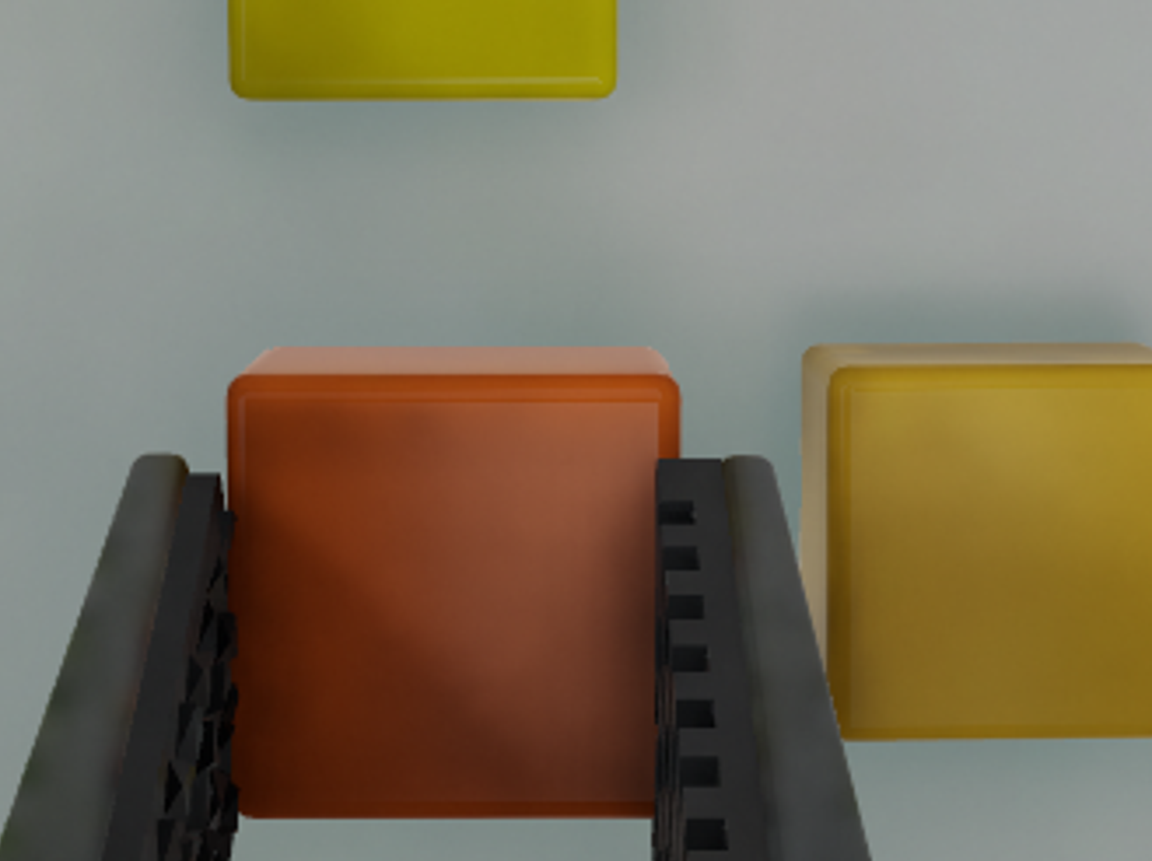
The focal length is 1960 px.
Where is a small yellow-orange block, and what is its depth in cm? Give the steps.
Pixel: (1066, 523)
Edges: (1004, 343), (1004, 737)
Size in pixels = 737 − 343 = 394 px
Real size ≈ 3.0 cm
Depth = focal length × real size ÷ size in pixels = 1960 × 3.0 ÷ 394 = 14.9 cm
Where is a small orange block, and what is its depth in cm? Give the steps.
Pixel: (365, 621)
Edges: (453, 346), (453, 819)
Size in pixels = 819 − 346 = 473 px
Real size ≈ 3.0 cm
Depth = focal length × real size ÷ size in pixels = 1960 × 3.0 ÷ 473 = 12.4 cm
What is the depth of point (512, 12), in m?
0.143
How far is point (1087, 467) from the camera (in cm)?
14.7
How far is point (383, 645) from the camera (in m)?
0.124
